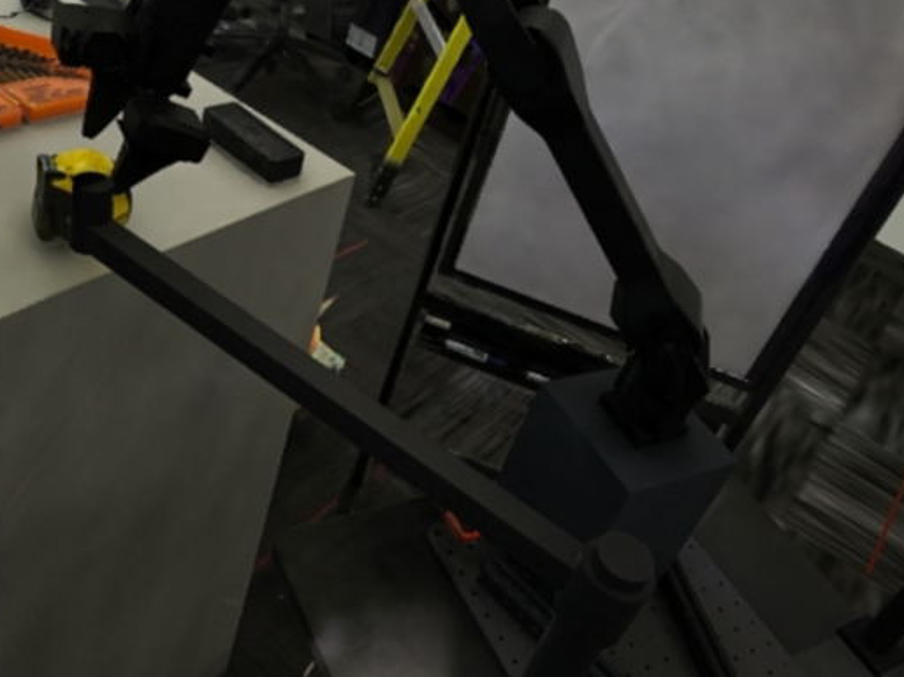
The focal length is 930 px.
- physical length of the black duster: 13 cm
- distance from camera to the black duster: 102 cm
